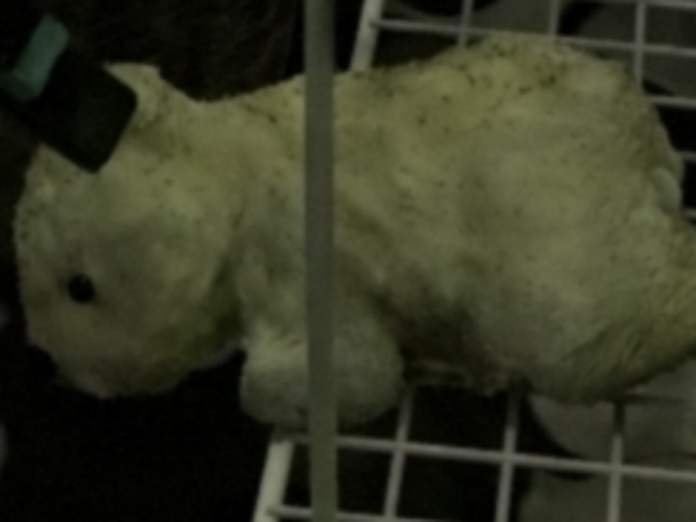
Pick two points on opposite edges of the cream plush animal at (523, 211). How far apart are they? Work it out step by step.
Real size ≈ 9.4 cm
Opposite edges: (503, 34), (544, 396)
Apparent size = √((544 − 503)² + (396 − 34)²) = 364 px
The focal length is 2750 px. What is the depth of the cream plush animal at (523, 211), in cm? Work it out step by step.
Depth = focal length × real size ÷ apparent size = 2750 × 9.4 ÷ 364 = 71.0 cm
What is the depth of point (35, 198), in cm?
66.7
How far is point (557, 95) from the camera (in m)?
0.68
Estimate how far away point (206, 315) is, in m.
0.68
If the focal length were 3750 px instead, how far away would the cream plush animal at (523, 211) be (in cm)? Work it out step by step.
Depth = focal length × real size ÷ apparent size = 3750 × 9.4 ÷ 364 = 96.8 cm
